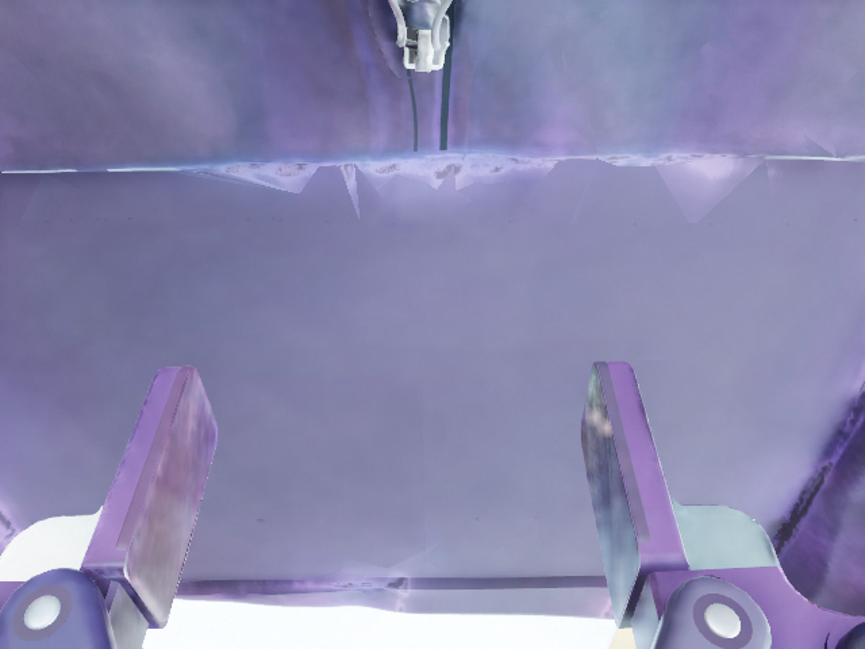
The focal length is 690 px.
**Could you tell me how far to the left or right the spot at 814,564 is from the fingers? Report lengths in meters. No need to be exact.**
right: 0.15 m

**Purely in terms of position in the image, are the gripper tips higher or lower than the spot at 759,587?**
higher

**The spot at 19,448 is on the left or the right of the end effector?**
left

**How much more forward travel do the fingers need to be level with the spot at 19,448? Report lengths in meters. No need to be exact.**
roughly 0.05 m

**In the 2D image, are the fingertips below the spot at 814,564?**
no

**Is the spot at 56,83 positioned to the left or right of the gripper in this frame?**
left

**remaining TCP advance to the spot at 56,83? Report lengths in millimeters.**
roughly 49 mm

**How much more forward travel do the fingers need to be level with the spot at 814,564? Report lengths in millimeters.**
roughly 33 mm

